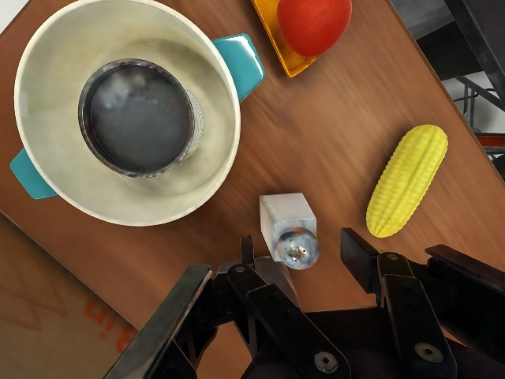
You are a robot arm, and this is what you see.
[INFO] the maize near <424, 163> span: 9 centimeters
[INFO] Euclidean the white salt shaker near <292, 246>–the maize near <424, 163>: 12 centimeters
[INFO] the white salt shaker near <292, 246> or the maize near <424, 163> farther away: the maize
